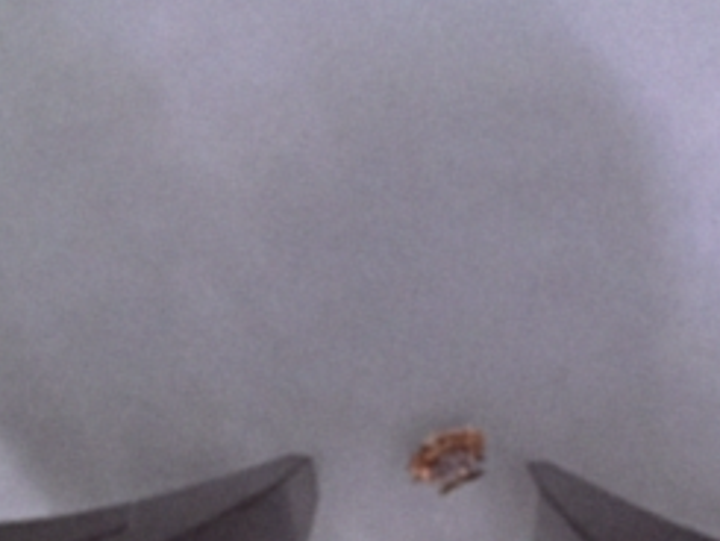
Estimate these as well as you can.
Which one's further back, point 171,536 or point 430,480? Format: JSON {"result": "point 430,480"}
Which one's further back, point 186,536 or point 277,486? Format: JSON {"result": "point 277,486"}
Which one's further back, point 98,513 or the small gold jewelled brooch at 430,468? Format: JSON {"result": "small gold jewelled brooch at 430,468"}
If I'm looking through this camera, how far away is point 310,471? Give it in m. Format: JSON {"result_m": 0.084}
